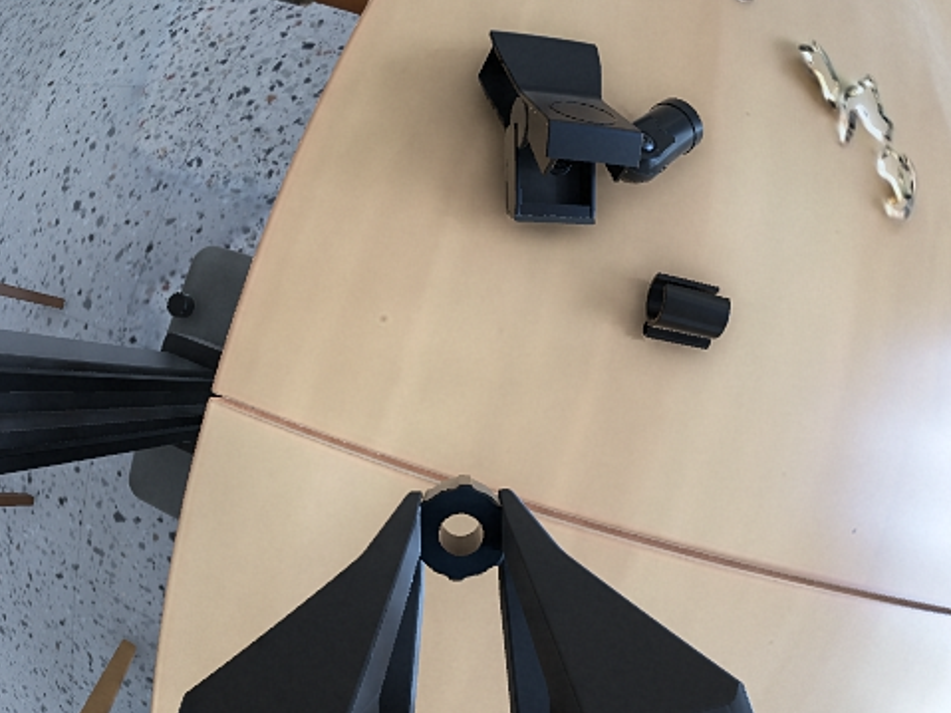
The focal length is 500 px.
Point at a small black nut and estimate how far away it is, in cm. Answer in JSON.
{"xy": [439, 549], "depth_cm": 10.3}
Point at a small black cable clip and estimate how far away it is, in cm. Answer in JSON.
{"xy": [695, 308], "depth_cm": 14.8}
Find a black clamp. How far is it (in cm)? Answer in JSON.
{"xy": [556, 177], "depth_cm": 16.3}
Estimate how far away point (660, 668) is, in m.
0.046
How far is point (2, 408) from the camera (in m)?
0.290
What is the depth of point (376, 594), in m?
0.067
